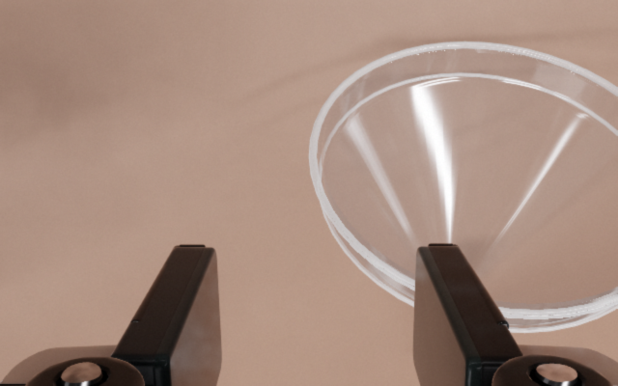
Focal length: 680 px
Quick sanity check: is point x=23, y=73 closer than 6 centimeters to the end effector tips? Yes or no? no
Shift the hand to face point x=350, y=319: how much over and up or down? right 1.4 centimeters and down 6.5 centimeters
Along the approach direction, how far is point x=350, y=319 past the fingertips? 13.3 centimeters
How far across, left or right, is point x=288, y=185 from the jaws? left 0.8 centimeters
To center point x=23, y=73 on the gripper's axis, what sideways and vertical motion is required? left 8.9 centimeters and up 3.0 centimeters
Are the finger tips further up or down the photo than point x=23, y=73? down
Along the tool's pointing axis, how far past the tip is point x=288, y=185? 11.9 centimeters
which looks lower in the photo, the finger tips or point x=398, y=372 point x=398, y=372
